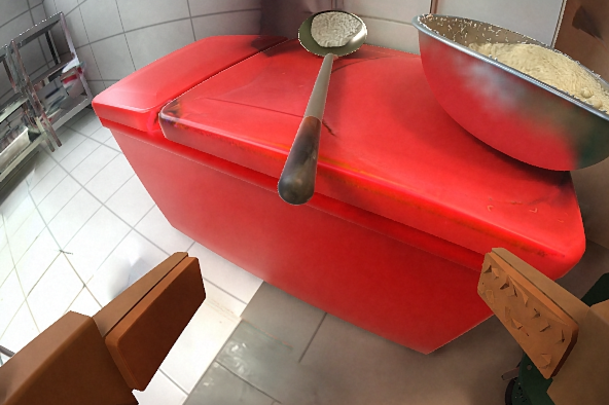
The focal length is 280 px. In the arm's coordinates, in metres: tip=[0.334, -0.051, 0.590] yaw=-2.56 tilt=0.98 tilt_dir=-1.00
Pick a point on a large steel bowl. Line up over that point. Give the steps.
Large steel bowl: at (477, 81)
Spot straight below the gripper: (331, 401)
Offset right in the picture ≈ 0.142 m
Offset up in the picture ≈ 0.212 m
Picture right, in the arm's axes = (cos(yaw), sin(yaw)) = (cos(-2.56), sin(-2.56)) = (-0.836, -0.549)
Picture up, in the arm's axes = (-sin(yaw), cos(yaw)) = (0.549, -0.836)
Move = offset right × picture right + offset up × picture up = 0.142 × (-0.836, -0.549) + 0.212 × (0.549, -0.836) = (-0.002, -0.255) m
Goal = tip + move = (0.334, -0.051) + (-0.002, -0.255) = (0.332, -0.306) m
Length of the move = √((-0.002)² + (-0.255)²) = 0.255 m
Already lined up (within 0.02 m)? 0.255 ≥ 0.02, so no
